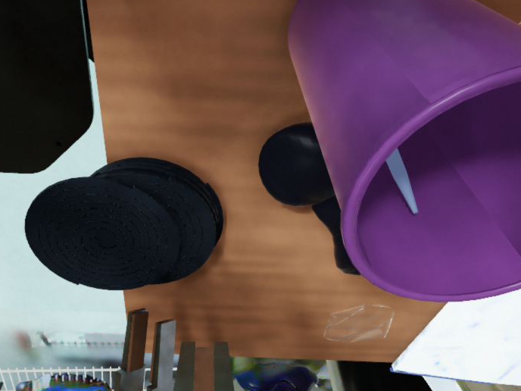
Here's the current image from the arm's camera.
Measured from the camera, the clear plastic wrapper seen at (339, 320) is 43.2 centimetres away.
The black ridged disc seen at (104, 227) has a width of 11.7 centimetres.
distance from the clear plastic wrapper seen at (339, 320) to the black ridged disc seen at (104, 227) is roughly 24.5 centimetres
